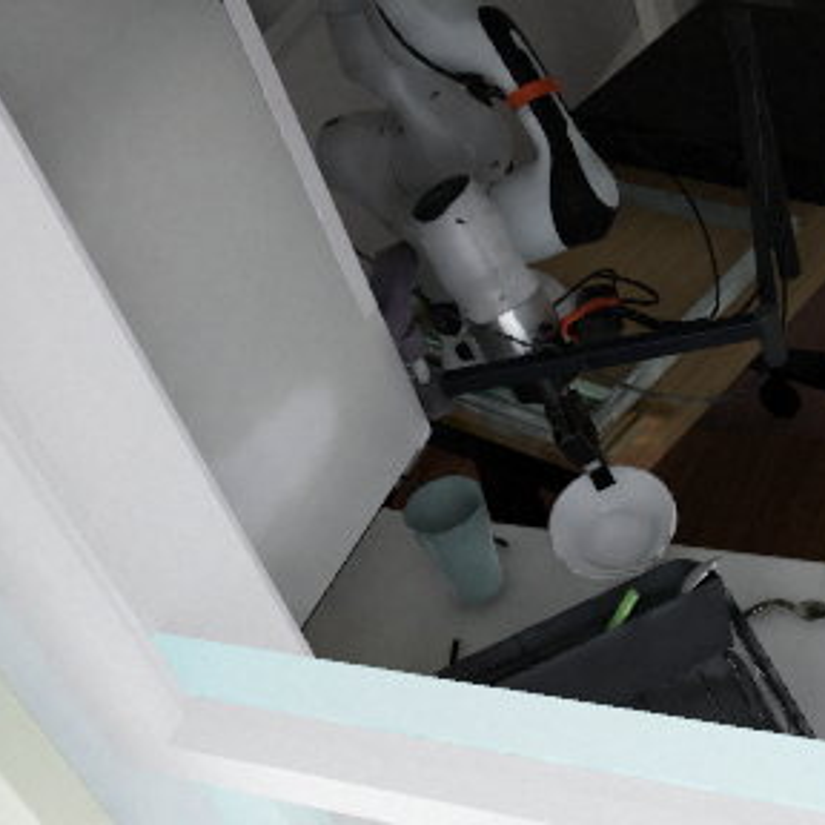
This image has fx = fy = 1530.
Give me the width of the white bowl at <611, 531>, please. Use m.
The white bowl at <611, 531>: about 0.13 m.
Before I go further, how long is the teal cup at <462, 514>? Use m.
Maybe 0.14 m.
gripper aperture needed for the teal cup at <462, 514>? Use m.
That'd be about 0.08 m.
What's the depth to the white bowl at <611, 531>? Use m.
Close to 1.63 m.
Distance from the white bowl at <611, 531> to the teal cup at <462, 514>? Use m.
Around 0.18 m, point to point.
